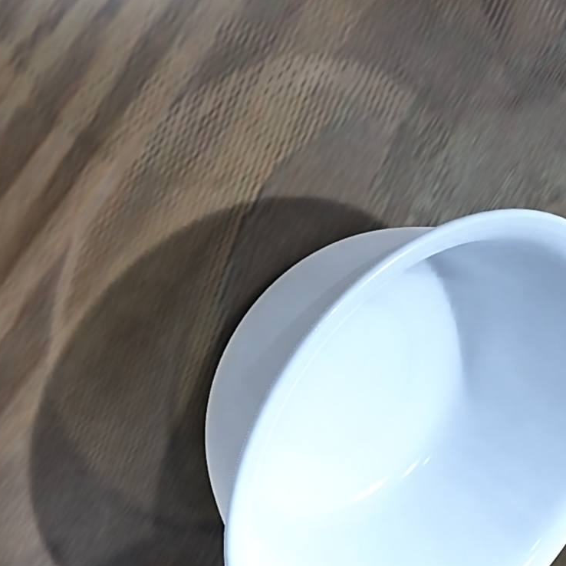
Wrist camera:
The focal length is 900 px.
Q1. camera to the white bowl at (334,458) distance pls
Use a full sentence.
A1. The camera depth at the white bowl at (334,458) is 0.243 meters.

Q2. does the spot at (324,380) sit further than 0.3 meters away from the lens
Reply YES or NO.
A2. NO

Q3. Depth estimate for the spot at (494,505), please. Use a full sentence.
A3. Measured from the camera, the spot at (494,505) is 0.244 meters away.

